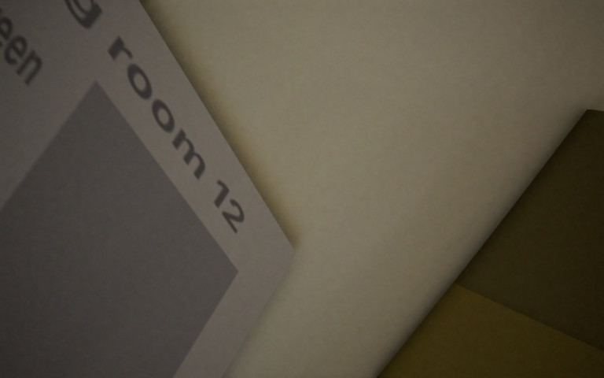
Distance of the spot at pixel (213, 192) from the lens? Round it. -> Around 6 inches
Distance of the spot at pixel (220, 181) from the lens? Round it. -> Around 6 inches
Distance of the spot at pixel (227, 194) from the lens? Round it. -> Around 6 inches
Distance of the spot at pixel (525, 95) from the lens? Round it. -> Around 10 inches
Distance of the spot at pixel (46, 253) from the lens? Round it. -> Around 5 inches
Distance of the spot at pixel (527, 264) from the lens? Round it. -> Around 9 inches
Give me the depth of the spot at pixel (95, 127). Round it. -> Around 5 inches
